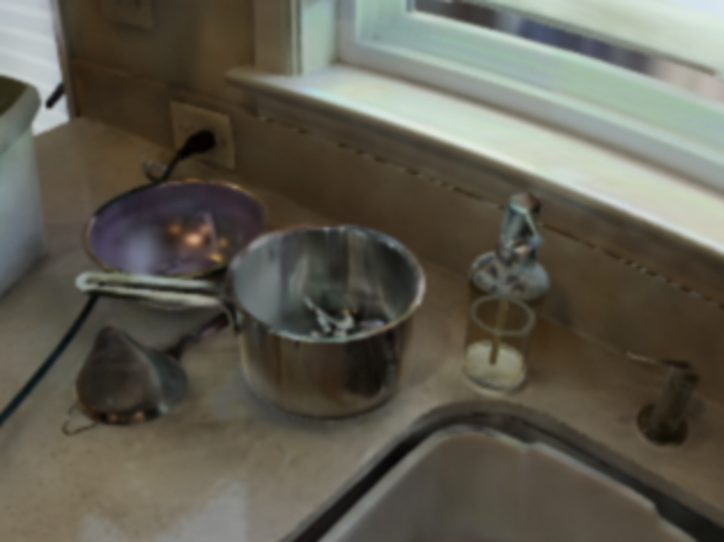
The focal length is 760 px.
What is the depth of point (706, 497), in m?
0.563
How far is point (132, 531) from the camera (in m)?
0.579
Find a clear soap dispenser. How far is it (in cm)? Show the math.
Pixel: (497, 359)
Endpoints: (466, 316), (535, 330)
Apparent size = sqrt((535 - 466)^2 + (330 - 316)^2) = 70 px
True size: about 6.3 cm
Depth = focal length * true size / apparent size = 760 * 6.3 / 70 = 68.4 cm
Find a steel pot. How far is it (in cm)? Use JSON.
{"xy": [375, 285], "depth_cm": 72.9}
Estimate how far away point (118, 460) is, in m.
0.638
